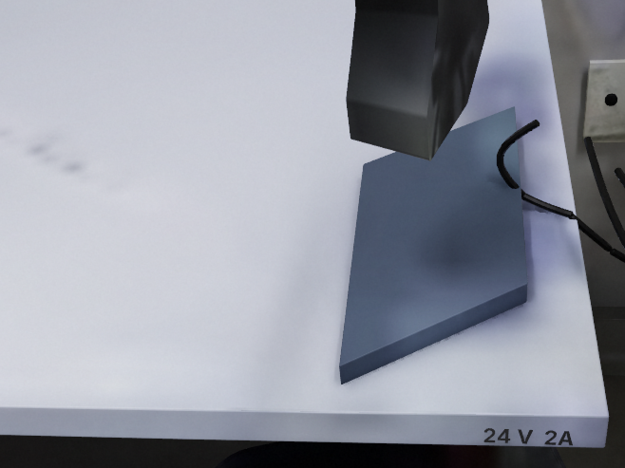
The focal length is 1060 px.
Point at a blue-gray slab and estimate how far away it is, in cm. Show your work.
Location: (401, 284)
Opposite edges: (352, 250), (524, 238)
Apparent size = sqrt((524 - 352)^2 + (250 - 238)^2) = 172 px
Physical size: about 10.8 cm
Distance from the camera = focal length * physical size / apparent size = 1060 * 10.8 / 172 = 66.6 cm
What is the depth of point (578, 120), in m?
1.344
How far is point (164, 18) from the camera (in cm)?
100.1
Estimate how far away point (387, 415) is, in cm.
59.5
